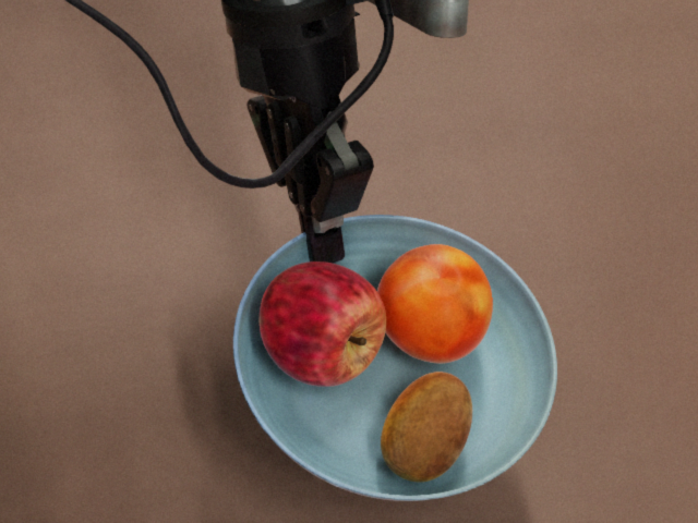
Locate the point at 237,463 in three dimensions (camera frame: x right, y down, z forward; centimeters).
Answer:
(-7.1, 12.9, 119.2)

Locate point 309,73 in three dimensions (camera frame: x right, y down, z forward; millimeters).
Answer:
(-23, -108, 1078)

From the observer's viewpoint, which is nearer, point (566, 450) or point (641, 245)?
point (566, 450)

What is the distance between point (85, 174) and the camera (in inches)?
52.65

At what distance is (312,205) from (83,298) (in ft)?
0.720

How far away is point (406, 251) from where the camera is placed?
1189mm

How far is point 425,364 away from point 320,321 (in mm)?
102

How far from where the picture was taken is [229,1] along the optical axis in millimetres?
1079

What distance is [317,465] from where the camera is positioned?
3.603ft

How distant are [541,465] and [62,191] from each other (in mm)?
393

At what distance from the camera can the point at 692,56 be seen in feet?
4.792

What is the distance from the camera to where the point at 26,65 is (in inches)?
55.18

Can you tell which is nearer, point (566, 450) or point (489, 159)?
point (566, 450)

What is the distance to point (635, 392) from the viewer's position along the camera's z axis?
1251mm

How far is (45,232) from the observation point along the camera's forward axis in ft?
4.269

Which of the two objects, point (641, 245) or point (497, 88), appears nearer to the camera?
point (641, 245)

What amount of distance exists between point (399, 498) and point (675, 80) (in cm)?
51.4
